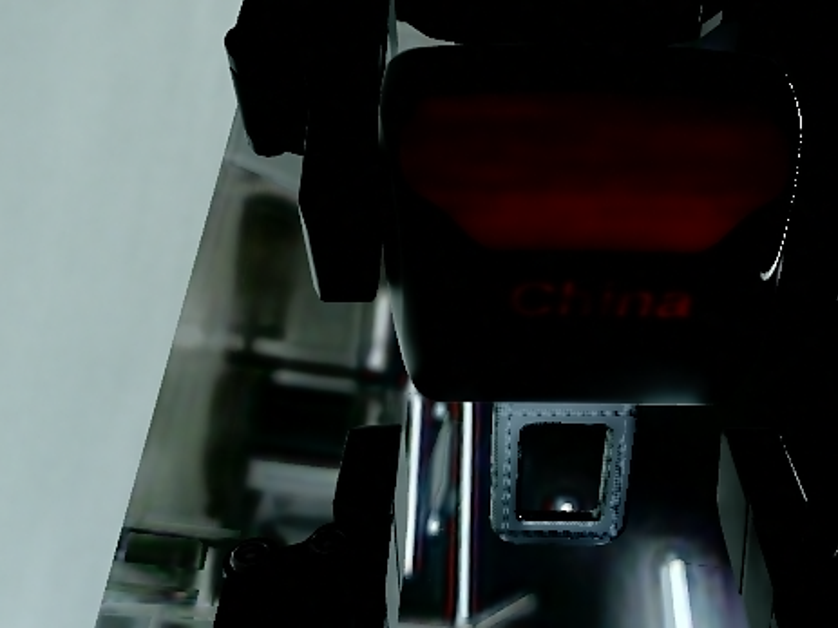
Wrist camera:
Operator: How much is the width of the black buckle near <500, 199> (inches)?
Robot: 1.8 inches
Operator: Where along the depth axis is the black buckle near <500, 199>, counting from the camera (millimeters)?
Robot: 132 millimeters
